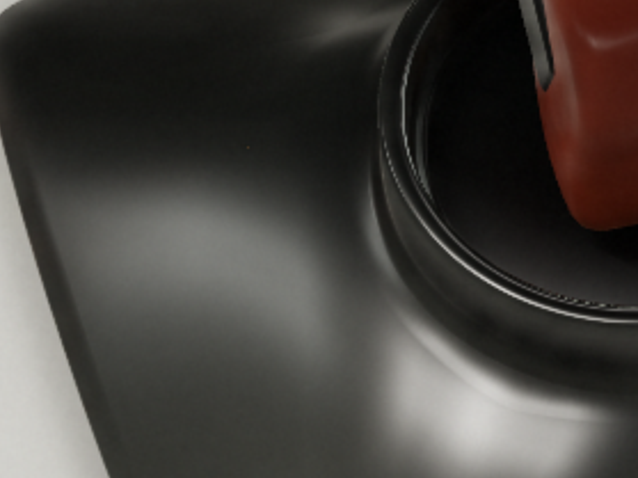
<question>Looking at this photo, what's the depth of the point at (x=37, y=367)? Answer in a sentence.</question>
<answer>The camera is 829 millimeters from the point at (x=37, y=367).</answer>
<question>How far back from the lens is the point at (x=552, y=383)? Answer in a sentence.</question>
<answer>It's roughly 766 millimeters from the lens.</answer>
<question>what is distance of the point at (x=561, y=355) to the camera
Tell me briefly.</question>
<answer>762 millimeters or so.</answer>
